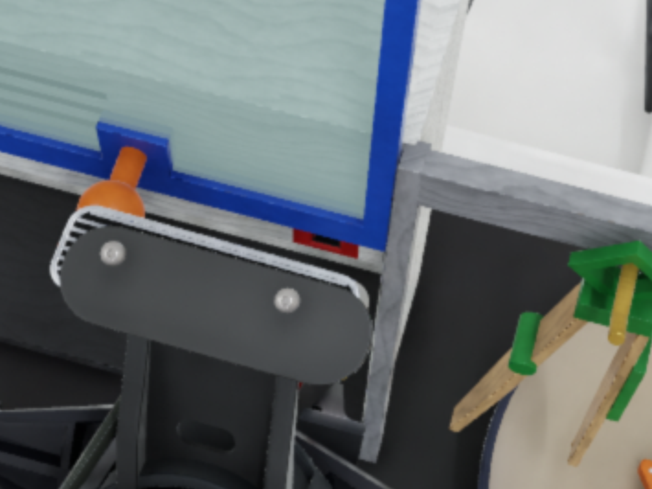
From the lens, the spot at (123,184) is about 486 millimeters away.
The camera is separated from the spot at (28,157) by 522 millimeters.
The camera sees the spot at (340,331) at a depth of 367 millimeters.
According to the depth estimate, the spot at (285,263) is 375 millimeters from the camera.
